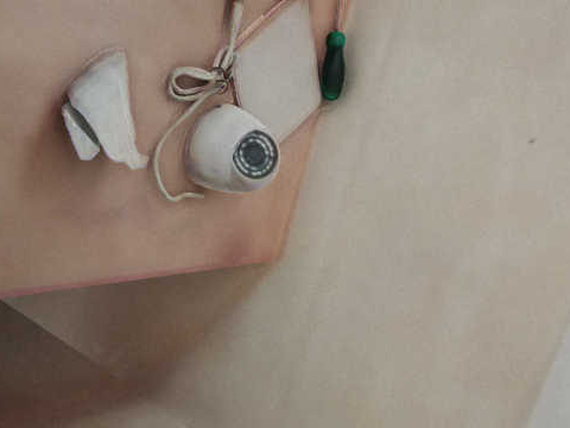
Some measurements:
From this vantage point, how far off is the white crumpled tissue at [95, 104]? approx. 76.0 cm
From this vantage point, how far off is the spot at [398, 102]? approx. 105.6 cm
From this vantage point, how far off is the spot at [78, 8]? approx. 75.3 cm
From this vantage point, how far off is the spot at [106, 419]? approx. 121.3 cm
From this vantage point, how far off is the spot at [220, 304]? approx. 121.7 cm
